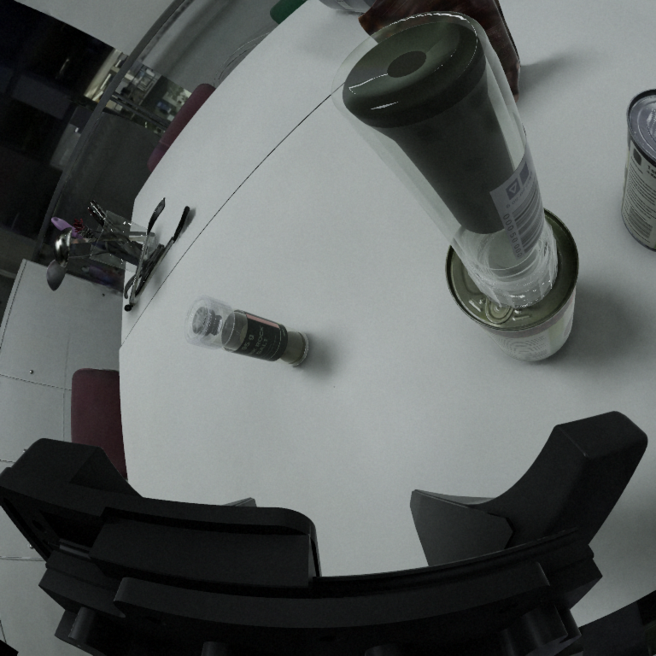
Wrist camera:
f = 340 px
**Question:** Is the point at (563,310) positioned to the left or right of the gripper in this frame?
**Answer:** right

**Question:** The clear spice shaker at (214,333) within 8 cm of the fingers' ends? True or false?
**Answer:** false

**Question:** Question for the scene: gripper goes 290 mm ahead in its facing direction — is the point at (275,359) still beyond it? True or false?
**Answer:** false

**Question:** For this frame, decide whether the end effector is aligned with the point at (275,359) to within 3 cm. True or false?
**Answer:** false

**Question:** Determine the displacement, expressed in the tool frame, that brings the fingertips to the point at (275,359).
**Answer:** 5.4 cm left; 2.5 cm down; 21.3 cm forward

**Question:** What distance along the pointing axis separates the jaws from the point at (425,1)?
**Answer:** 17.5 cm

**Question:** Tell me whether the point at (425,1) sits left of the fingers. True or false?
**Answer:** false

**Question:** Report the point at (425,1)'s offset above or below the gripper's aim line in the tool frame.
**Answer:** 33.6 cm up

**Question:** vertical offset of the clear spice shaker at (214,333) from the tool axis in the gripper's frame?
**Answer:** 2.5 cm up

